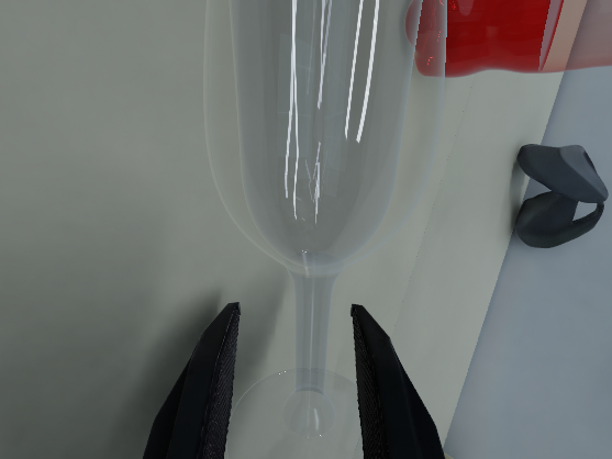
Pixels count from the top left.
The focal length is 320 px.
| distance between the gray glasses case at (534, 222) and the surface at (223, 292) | 0.545 meters |
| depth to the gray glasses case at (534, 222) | 0.514 meters |
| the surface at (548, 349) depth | 0.550 meters |
